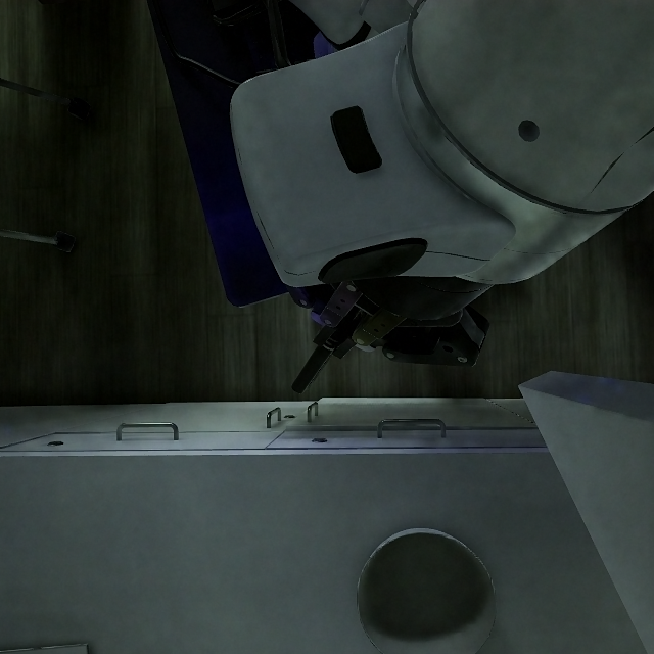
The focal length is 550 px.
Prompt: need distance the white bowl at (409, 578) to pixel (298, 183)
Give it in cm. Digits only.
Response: 71.5

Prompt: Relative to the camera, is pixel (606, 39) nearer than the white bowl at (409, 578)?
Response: yes

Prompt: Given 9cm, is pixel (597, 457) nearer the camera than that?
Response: no

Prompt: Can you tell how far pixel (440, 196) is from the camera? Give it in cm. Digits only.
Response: 15.3

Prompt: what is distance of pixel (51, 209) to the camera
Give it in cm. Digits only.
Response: 175.3

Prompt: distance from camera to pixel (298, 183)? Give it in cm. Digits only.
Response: 15.5

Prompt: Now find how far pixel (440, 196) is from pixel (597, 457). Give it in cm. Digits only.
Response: 11.8

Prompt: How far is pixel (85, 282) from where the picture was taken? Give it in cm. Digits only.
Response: 173.0

